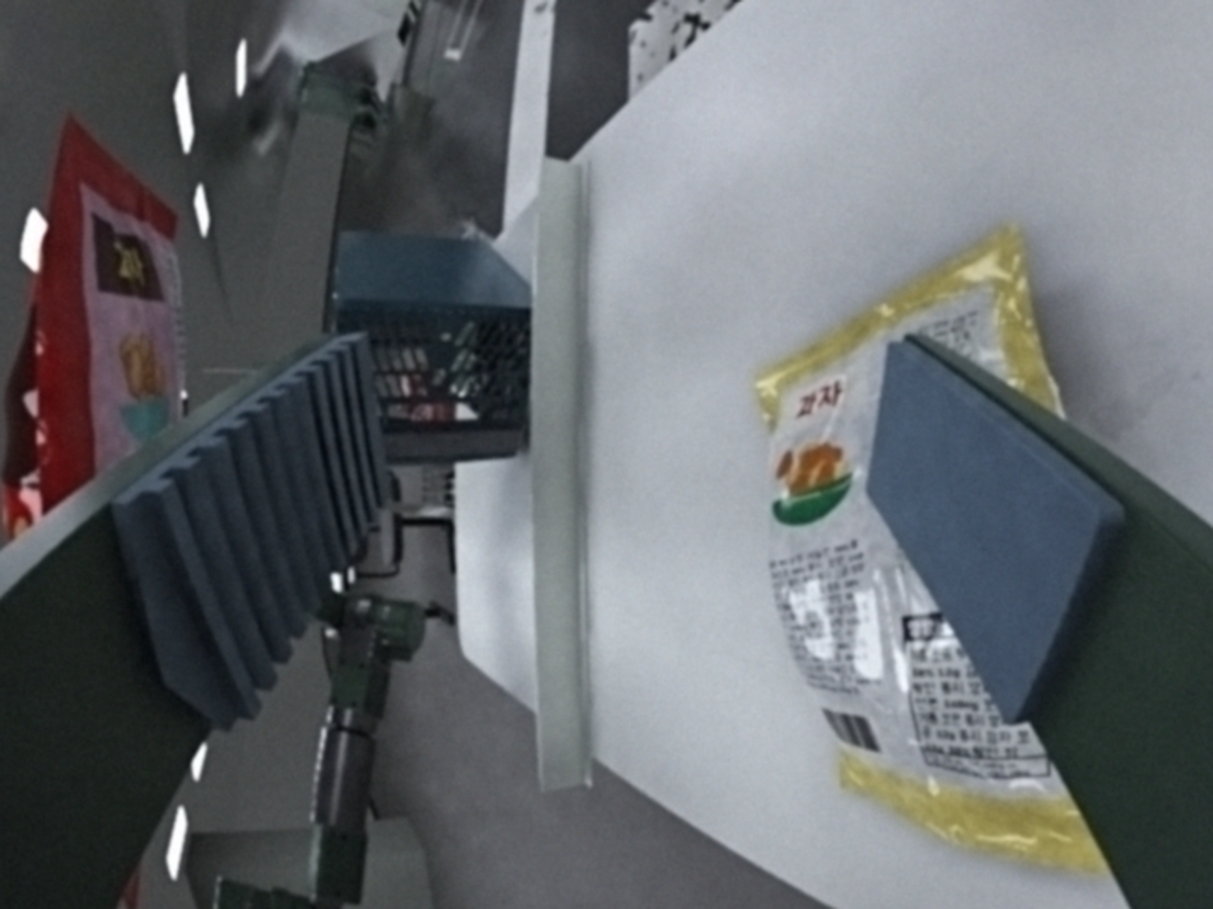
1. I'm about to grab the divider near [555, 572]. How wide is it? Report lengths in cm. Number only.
4.9
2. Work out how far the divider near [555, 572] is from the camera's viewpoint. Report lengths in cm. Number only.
54.3
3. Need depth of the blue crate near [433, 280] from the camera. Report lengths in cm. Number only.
61.8
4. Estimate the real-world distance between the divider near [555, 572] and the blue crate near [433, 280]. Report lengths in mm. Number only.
319
